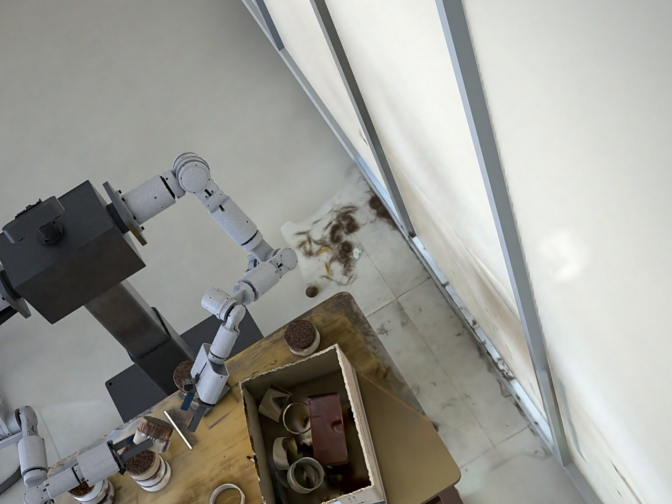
Tell me how wide the reddish-brown rectangular case is. 0.3 ft.
How far into the scene is the open cardboard box at (x=280, y=375), counting from the camera? 11.6 ft.
What is the distance between the camera and the reddish-brown rectangular case? 11.4 ft.
